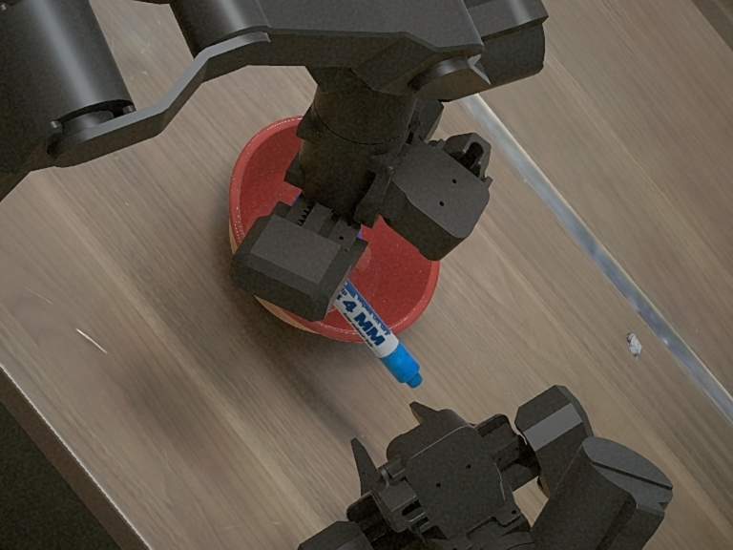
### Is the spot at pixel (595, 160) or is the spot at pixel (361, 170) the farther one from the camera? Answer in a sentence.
Of the spot at pixel (595, 160) and the spot at pixel (361, 170), the one sitting further away is the spot at pixel (595, 160).

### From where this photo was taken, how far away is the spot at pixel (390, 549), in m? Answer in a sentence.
The depth of the spot at pixel (390, 549) is 1.48 m.

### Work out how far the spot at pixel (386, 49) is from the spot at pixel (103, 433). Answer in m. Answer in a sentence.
The direct distance between the spot at pixel (386, 49) and the spot at pixel (103, 433) works out to 0.39 m.

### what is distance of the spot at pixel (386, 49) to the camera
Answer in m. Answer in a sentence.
The depth of the spot at pixel (386, 49) is 1.35 m.

